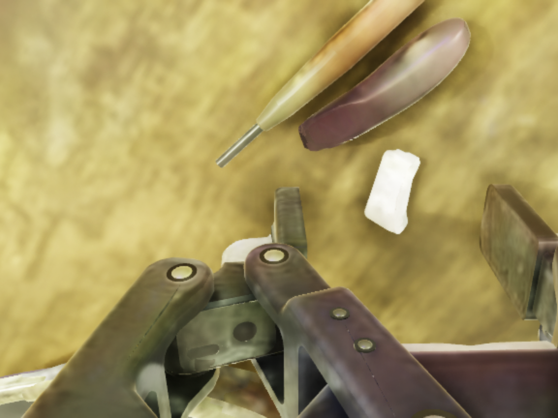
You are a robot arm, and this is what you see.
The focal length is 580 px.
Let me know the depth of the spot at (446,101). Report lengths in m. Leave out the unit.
0.159

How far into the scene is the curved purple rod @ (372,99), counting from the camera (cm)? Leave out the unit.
14.3

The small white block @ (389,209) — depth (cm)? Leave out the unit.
16.5

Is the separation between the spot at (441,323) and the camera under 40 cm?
Yes.

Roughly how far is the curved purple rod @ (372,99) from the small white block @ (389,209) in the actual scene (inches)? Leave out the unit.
1.4

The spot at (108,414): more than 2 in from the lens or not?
Yes.

